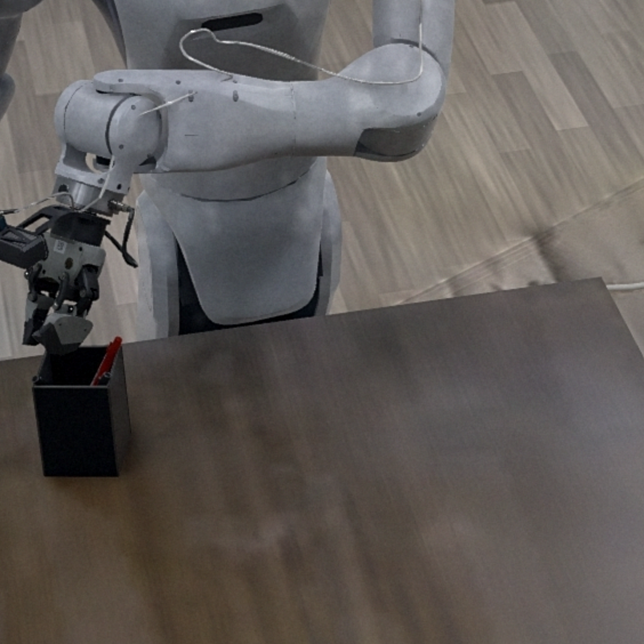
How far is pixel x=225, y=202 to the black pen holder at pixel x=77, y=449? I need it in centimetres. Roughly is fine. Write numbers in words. thirty-nine centimetres
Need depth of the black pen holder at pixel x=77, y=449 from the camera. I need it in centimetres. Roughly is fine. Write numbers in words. two hundred eighty-four centimetres
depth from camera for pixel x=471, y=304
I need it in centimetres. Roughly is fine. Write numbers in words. three hundred thirteen centimetres
